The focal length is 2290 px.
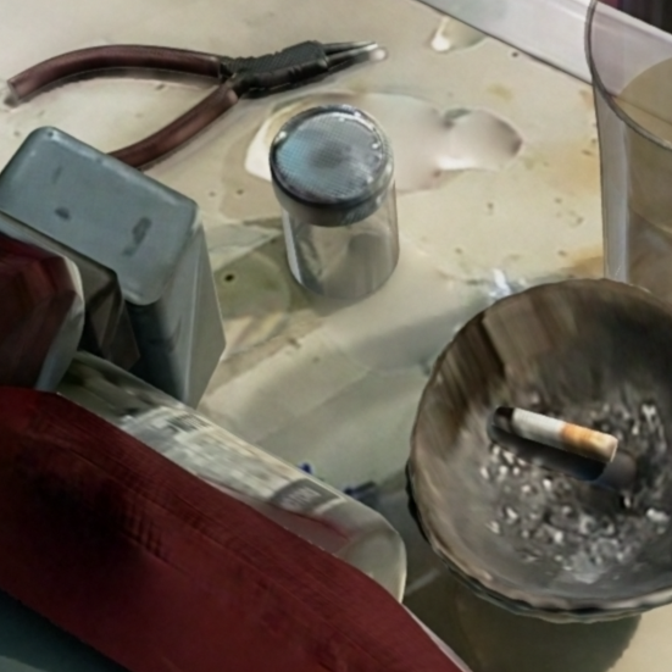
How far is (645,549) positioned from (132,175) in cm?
19.4

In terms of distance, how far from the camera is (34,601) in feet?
1.729

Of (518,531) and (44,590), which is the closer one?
(44,590)

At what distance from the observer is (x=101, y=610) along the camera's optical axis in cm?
52.6

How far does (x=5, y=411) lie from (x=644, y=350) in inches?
9.62

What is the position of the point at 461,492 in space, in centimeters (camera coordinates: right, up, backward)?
(3.8, -4.8, -69.7)

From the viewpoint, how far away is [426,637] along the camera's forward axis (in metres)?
0.541

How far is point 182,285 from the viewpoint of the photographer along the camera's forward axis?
62.9 cm

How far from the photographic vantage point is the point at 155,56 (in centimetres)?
85.6

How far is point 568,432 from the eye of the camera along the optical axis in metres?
0.701

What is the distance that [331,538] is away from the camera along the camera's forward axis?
563 millimetres

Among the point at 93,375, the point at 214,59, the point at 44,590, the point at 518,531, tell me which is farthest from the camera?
the point at 214,59

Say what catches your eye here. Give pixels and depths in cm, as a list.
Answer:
- dark red cloth [322,644]: 52.3 cm
- ashtray bowl [660,389]: 70.8 cm
- red handled pliers [215,105]: 84.3 cm

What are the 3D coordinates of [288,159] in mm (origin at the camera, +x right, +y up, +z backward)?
(-16, 59, -764)

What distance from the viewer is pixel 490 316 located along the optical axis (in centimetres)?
70.6

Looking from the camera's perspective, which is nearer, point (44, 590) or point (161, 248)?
point (44, 590)

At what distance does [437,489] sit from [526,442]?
4.0 cm
